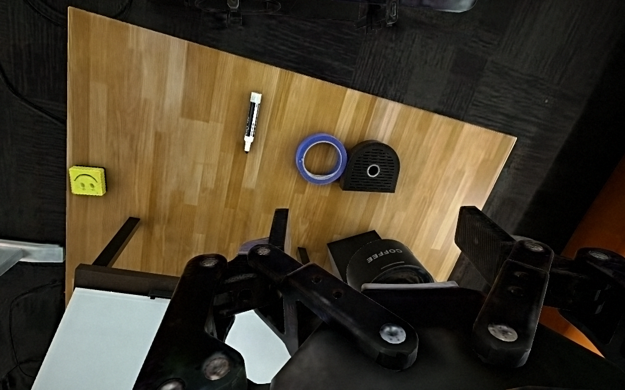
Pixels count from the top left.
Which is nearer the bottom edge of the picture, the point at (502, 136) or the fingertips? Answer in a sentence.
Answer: The fingertips are closer to the bottom edge than the point at (502, 136).
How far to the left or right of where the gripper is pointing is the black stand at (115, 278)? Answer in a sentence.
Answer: I'd say 32.0 cm left.
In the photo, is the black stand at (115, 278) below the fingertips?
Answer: Yes.
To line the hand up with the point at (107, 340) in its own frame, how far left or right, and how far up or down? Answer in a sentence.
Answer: Move the gripper 31.5 cm left and 27.3 cm down.
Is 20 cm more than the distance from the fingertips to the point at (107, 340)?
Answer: No
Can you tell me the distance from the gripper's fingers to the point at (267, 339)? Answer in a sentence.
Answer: I estimate 40.8 cm.
